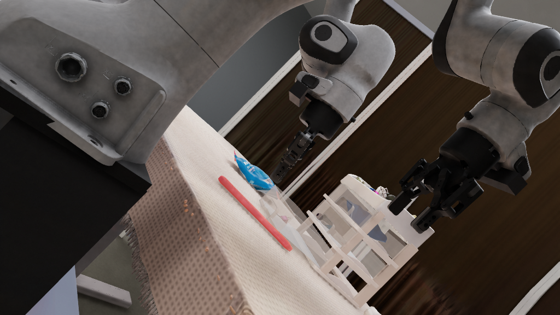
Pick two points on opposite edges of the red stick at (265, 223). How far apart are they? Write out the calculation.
Real span ≈ 19.8 cm
Edge pixels: (219, 176), (291, 249)
Span in the image = √((291 − 219)² + (249 − 176)²) = 103 px
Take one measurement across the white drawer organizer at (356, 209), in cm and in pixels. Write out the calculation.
Real span ≈ 20.8 cm
Edge pixels: (306, 257), (372, 191)
Span in the image = √((372 − 306)² + (257 − 191)²) = 93 px
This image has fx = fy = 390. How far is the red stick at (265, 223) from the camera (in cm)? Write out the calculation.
Depth = focal length × real span ÷ span in the image = 390 × 19.8 ÷ 103 = 75.0 cm
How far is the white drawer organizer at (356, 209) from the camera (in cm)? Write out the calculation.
Depth = focal length × real span ÷ span in the image = 390 × 20.8 ÷ 93 = 87.2 cm
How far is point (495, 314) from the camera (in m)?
1.228
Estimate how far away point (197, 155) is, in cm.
81.0
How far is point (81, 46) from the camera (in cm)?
33.5
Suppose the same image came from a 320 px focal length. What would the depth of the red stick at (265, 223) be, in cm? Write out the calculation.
Depth = focal length × real span ÷ span in the image = 320 × 19.8 ÷ 103 = 61.5 cm
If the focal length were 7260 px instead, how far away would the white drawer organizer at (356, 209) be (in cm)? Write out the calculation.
Depth = focal length × real span ÷ span in the image = 7260 × 20.8 ÷ 93 = 1623.7 cm
